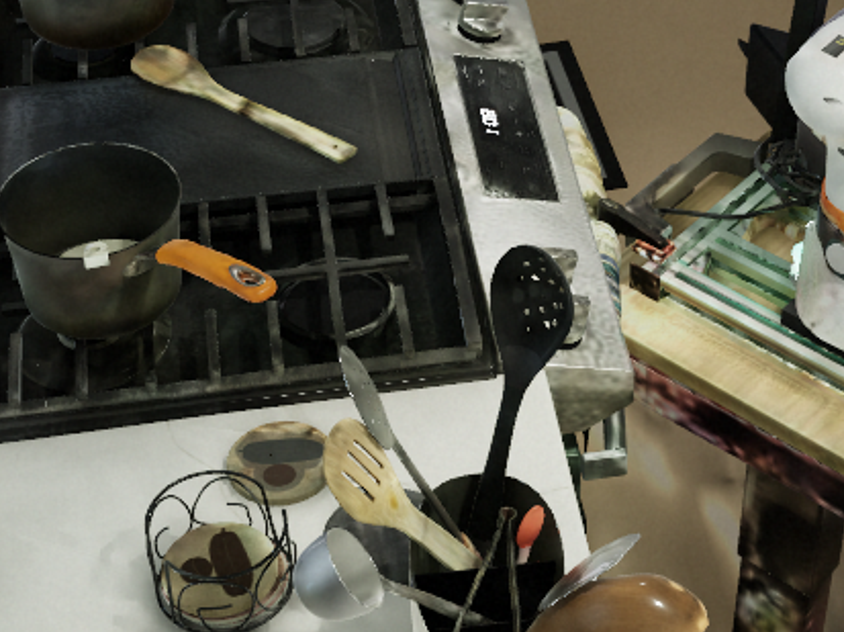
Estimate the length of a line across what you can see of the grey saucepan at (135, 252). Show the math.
Actual span ~ 18.0 cm
Edges: (109, 143), (153, 322)
Span in the image = sqrt((153 - 109)**2 + (322 - 143)**2) = 184 px
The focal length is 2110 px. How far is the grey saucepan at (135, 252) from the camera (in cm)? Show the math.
Depth = focal length * actual span / span in the image = 2110 * 18.0 / 184 = 206.4 cm
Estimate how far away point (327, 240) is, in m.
2.06
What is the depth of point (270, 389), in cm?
193.7
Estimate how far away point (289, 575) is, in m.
1.77
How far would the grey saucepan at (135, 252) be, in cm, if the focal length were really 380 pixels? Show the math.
Depth = focal length * actual span / span in the image = 380 * 18.0 / 184 = 37.2 cm
